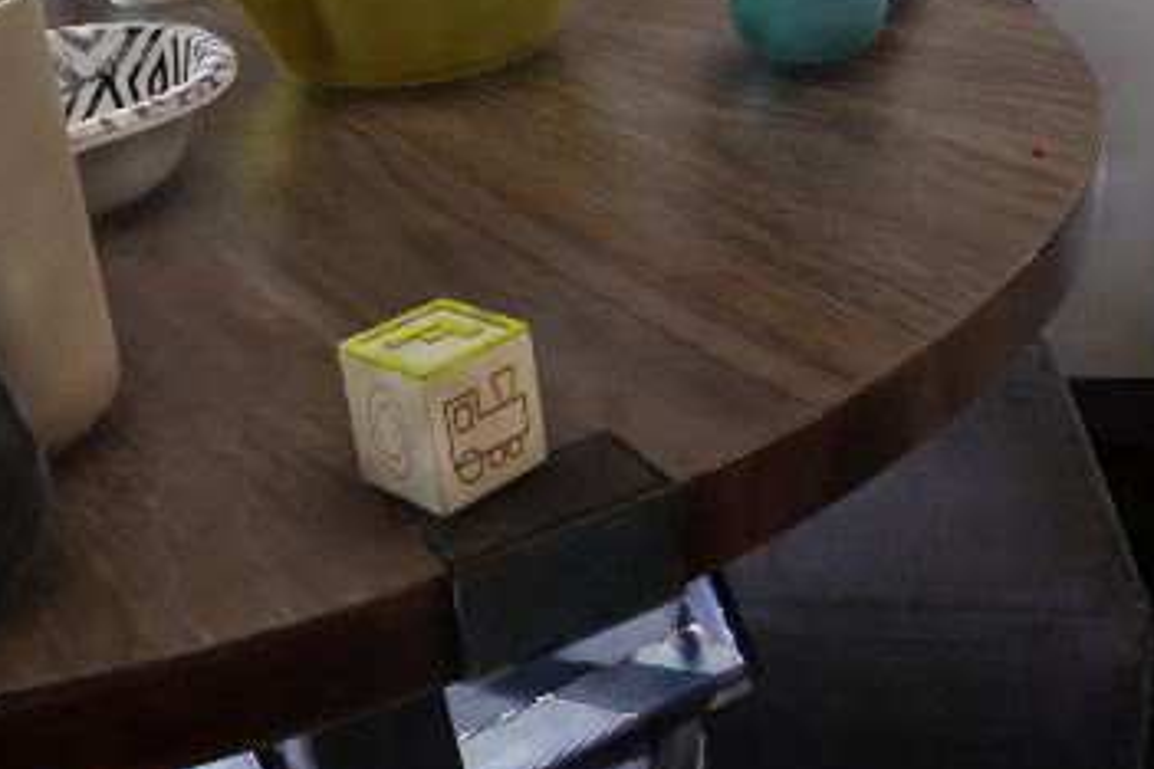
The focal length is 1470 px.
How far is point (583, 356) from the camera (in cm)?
35.4
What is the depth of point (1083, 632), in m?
1.273
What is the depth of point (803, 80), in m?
0.541
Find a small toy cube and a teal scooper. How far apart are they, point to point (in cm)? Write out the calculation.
Small toy cube: at (422, 389), depth: about 28.1 cm
Teal scooper: at (797, 24), depth: about 52.8 cm
Offset across the image: about 15.5 cm
Depth offset = 52.8 - 28.1 = 24.7 cm
Distance = sqrt(offset across the image^2 + depth offset^2) = sqrt(15.5^2 + 24.7^2) = 29.2 cm
